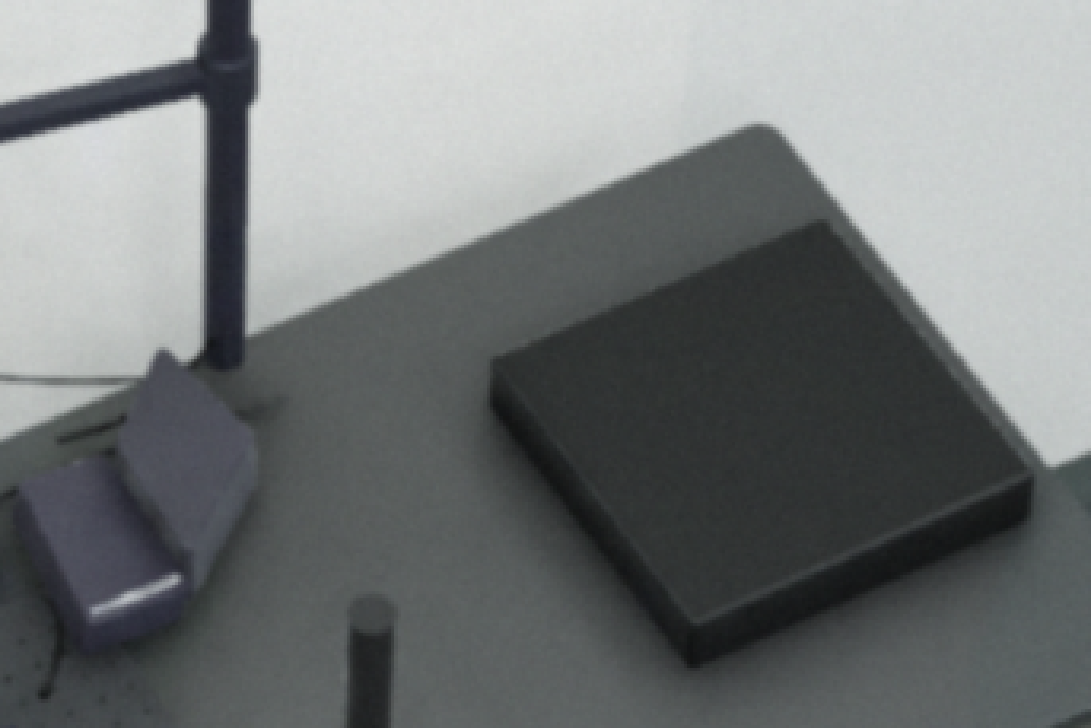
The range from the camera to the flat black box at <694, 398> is 4.85 metres.
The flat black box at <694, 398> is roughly 0.31 metres across.
